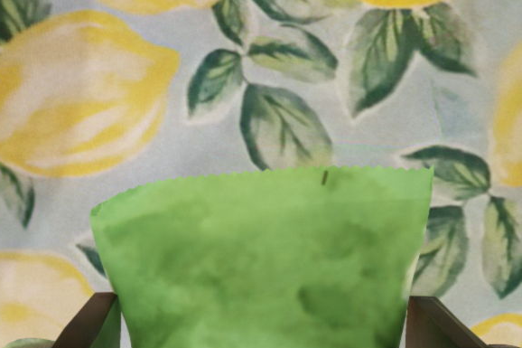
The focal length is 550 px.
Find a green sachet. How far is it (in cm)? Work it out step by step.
Position in the image: (185, 276)
Edges: (105, 273), (413, 273)
Size in the image = 413 − 105 = 308 px
Physical size ≈ 8.0 cm
Distance from the camera = focal length × physical size ÷ size in the image = 550 × 8.0 ÷ 308 = 14.3 cm
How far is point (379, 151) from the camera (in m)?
0.228
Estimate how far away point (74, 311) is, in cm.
24.8
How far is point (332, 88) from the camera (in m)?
0.227
